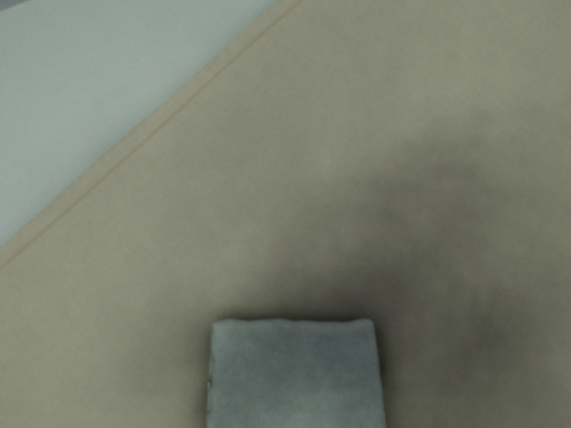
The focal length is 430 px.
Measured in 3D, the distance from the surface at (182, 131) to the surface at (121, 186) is 3.8 centimetres.
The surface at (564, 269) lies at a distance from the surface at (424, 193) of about 6.7 centimetres.
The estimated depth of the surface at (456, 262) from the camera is 18.6 centimetres.
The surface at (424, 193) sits 19.3 centimetres from the camera.
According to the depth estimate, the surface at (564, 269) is 18.4 centimetres from the camera.
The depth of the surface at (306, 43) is 21.2 centimetres.
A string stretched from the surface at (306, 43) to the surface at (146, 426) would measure 18.8 centimetres.
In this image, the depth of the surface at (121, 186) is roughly 19.7 centimetres.
